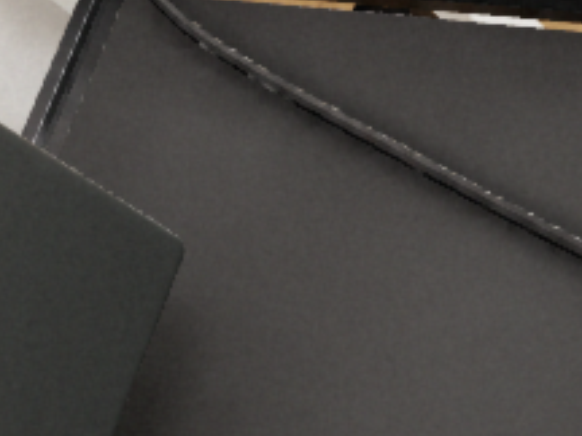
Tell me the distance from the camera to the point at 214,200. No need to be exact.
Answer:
~30 inches
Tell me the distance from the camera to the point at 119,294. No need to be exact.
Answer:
~25 inches
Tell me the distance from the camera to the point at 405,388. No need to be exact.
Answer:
~27 inches
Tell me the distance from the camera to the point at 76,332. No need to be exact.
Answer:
~25 inches
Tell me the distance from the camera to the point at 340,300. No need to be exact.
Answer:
~28 inches
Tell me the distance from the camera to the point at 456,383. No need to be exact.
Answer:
~26 inches
